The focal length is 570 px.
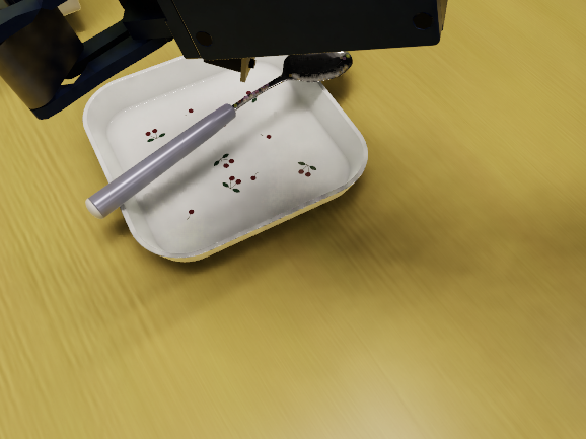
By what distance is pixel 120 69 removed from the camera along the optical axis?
0.185 meters

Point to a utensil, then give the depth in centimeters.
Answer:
(153, 163), 32.9 centimeters

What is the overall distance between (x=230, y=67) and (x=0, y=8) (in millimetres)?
81

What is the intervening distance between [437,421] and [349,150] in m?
0.170

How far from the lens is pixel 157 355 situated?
1.009 feet

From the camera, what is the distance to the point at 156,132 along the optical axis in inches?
15.18

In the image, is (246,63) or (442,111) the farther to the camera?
(442,111)

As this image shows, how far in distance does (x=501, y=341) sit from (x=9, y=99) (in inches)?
14.33

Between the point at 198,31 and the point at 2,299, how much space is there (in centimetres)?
22.9

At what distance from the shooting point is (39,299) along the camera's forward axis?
0.326 metres

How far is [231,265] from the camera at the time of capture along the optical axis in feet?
1.103

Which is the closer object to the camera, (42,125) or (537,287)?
(537,287)

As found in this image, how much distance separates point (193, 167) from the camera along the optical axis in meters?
0.369

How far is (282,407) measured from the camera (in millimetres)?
292

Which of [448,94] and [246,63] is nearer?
[246,63]

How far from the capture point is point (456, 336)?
0.311m

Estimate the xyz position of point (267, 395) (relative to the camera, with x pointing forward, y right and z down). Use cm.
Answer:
(29.5, -1.3, 9.1)

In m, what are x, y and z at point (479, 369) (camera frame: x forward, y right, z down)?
(0.301, 0.098, 0.079)
